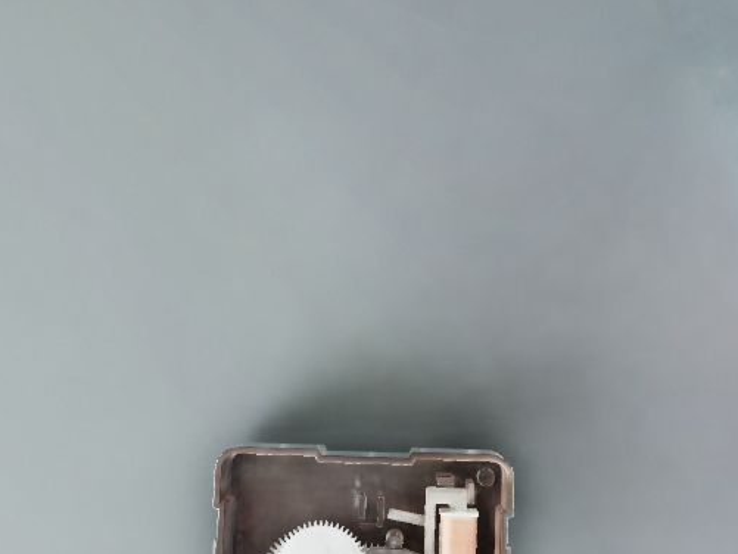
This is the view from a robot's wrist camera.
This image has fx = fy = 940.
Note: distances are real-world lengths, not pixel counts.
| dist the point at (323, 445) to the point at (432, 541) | 2.8 cm. |
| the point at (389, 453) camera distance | 18.2 cm. |
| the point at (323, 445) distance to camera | 18.2 cm. |
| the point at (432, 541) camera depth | 17.3 cm. |
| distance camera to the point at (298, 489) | 18.3 cm. |
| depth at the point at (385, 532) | 18.1 cm. |
